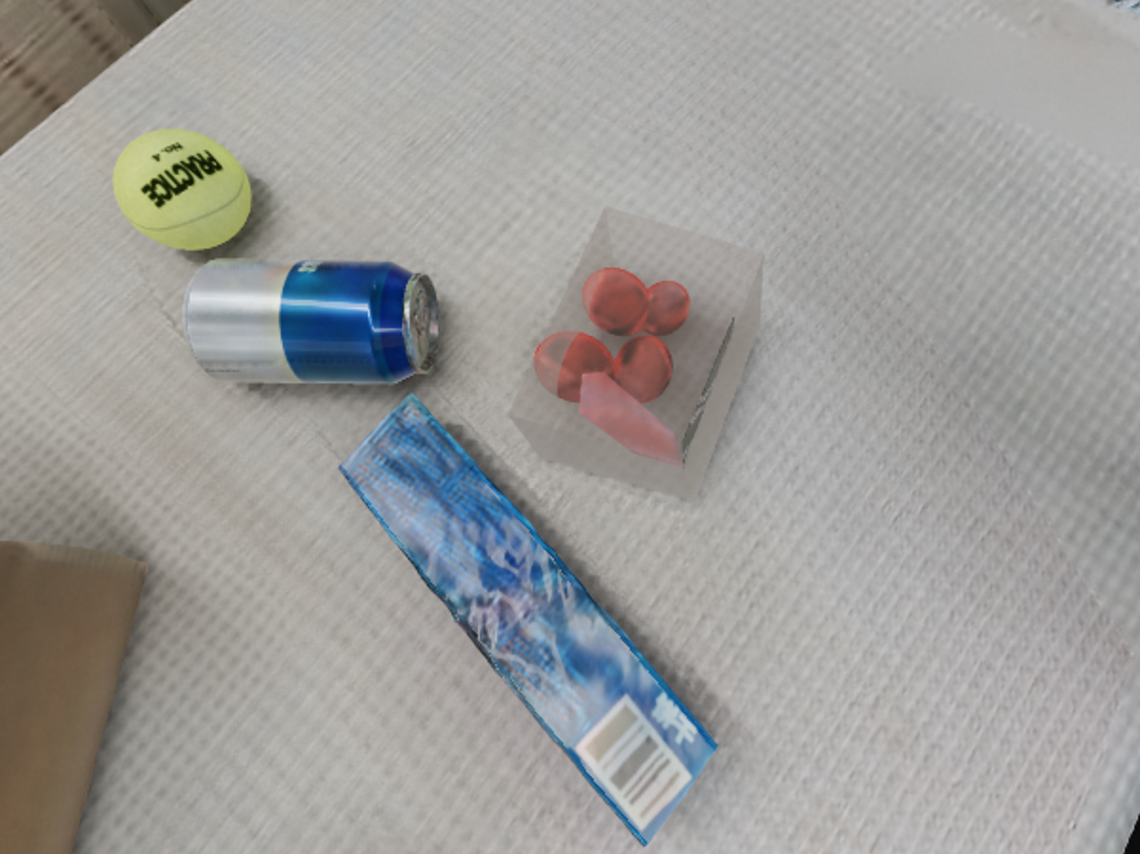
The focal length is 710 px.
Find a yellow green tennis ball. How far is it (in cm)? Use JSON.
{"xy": [192, 202], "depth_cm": 37.2}
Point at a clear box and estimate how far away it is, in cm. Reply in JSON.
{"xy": [607, 369], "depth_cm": 30.9}
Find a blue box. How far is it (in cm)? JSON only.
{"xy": [642, 729], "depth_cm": 28.8}
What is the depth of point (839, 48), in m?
0.475
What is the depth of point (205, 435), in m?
0.380
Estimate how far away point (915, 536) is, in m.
0.365
